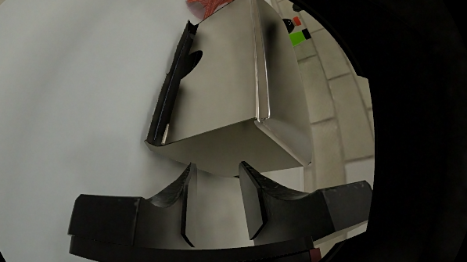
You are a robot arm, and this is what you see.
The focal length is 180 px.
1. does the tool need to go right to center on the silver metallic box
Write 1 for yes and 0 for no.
1
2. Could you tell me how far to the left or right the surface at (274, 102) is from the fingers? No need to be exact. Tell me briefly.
That's 4 centimeters to the right.
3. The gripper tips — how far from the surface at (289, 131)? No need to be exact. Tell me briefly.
roughly 6 centimeters
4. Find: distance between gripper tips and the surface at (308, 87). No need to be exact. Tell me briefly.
That's about 40 centimeters.
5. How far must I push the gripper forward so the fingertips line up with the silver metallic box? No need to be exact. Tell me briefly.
Estimated 4 centimeters.
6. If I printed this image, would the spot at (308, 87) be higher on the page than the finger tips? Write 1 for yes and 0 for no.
1.
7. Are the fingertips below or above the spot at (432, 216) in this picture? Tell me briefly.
The fingertips appear above the spot at (432, 216) in the picture.
